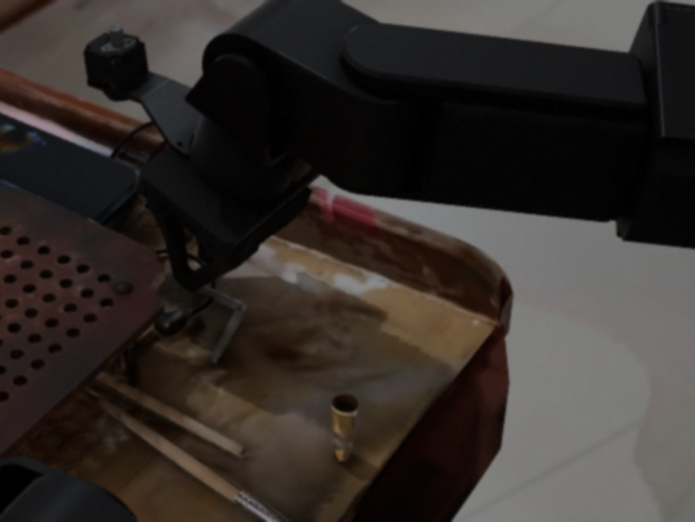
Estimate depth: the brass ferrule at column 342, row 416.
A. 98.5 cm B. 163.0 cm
A.
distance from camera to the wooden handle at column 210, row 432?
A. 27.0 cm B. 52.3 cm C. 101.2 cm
C.
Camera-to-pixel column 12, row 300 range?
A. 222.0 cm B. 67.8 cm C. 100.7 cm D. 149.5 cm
C.
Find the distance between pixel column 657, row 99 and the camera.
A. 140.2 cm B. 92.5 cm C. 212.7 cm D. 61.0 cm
B.
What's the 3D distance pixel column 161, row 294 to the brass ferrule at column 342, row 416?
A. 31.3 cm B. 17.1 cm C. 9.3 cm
B.
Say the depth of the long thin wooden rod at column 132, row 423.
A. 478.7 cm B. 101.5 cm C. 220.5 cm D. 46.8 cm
B.
